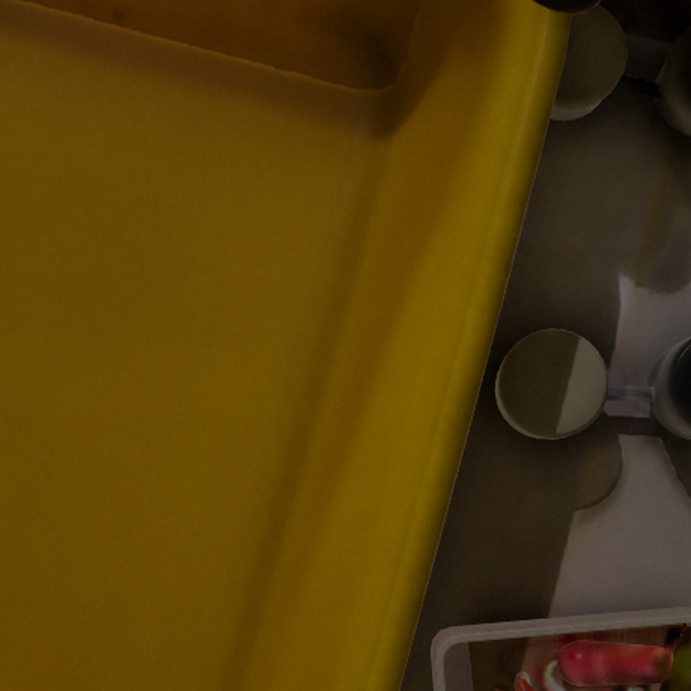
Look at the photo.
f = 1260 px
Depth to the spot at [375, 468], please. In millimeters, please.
~197 mm

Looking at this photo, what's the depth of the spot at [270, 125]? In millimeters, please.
~237 mm

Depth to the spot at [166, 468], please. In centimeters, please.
~22.9 cm

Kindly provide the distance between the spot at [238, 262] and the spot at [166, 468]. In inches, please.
~1.6 in

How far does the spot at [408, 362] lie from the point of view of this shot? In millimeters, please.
~197 mm

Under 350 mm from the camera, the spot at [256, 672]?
yes

